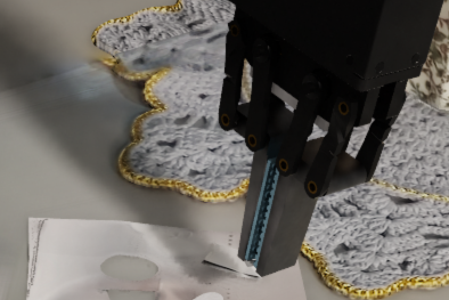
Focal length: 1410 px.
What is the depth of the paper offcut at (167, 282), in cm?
74.1
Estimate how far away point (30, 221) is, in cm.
77.3
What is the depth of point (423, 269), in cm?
77.8
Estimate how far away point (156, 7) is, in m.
0.983
